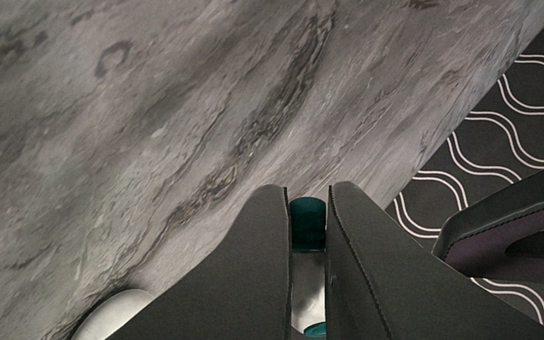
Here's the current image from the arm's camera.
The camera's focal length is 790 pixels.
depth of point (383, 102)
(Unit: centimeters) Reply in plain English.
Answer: I'd estimate 48.9 centimeters.
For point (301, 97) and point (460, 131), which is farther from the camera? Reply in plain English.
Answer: Point (460, 131).
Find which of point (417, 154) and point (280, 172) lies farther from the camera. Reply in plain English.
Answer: Point (417, 154) sits farther back.
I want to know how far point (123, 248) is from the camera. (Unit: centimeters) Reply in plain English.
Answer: It's 32.5 centimeters away.
